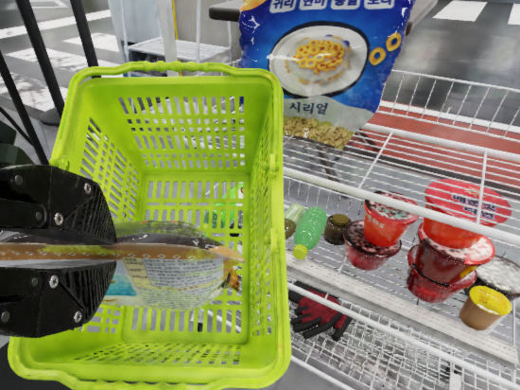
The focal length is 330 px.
What horizontal-and-vertical displacement aligns the gripper with the green basket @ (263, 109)?
Answer:
9.5 cm right, 19.2 cm up
how far do I still have to push forward to be even with the green basket
Answer:
Approx. 22.7 cm
